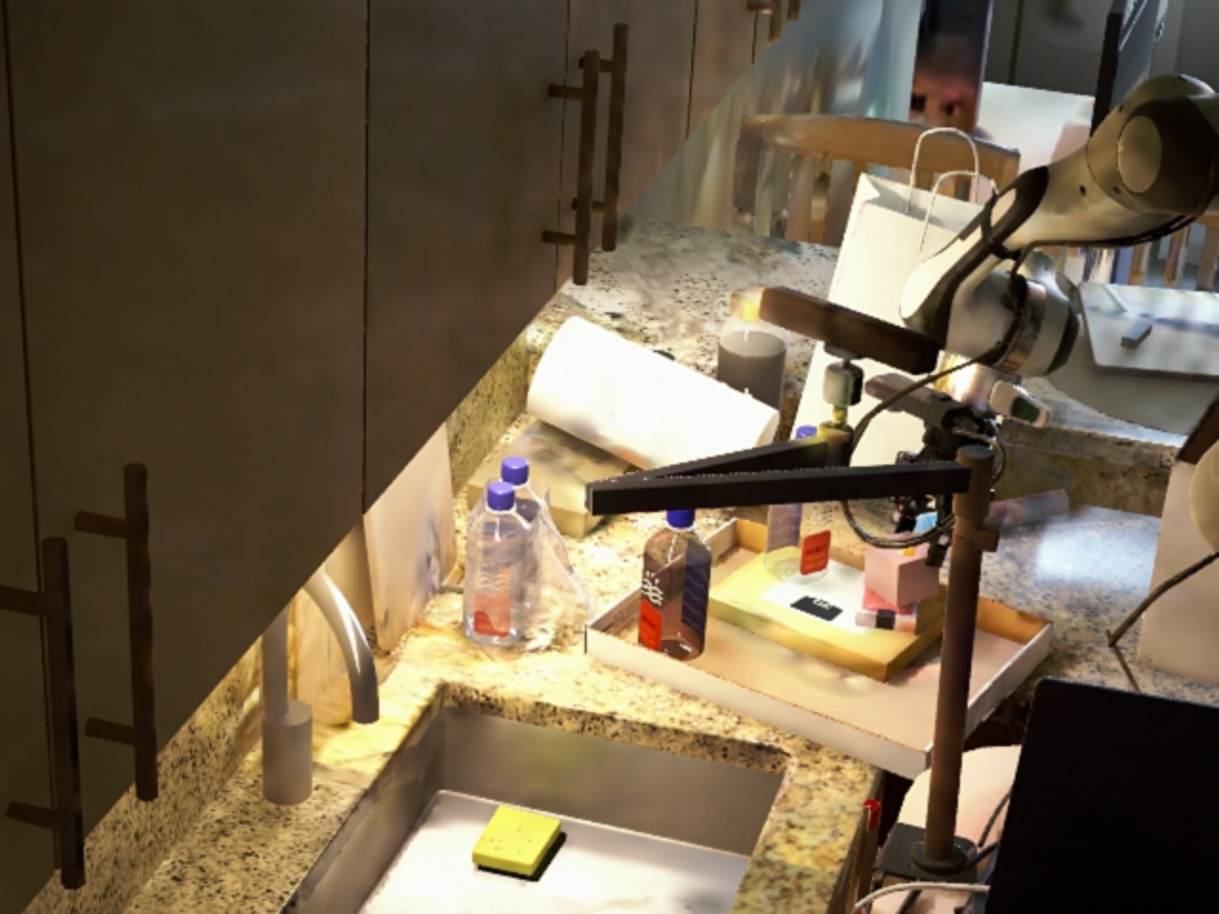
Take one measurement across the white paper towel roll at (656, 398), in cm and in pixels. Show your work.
Real span: about 13.1 cm
Edge pixels: (628, 460), (674, 361)
Span in pixels = sqrt((674 - 628)^2 + (460 - 361)^2) = 109 px
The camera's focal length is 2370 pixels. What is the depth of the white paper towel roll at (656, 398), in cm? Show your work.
Depth = focal length * real span / span in pixels = 2370 * 13.1 / 109 = 284.8 cm
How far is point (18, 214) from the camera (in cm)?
105.5
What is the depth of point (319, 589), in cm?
207.5
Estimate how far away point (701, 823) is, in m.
2.47
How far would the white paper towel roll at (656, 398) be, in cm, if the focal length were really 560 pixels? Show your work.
Depth = focal length * real span / span in pixels = 560 * 13.1 / 109 = 67.3 cm
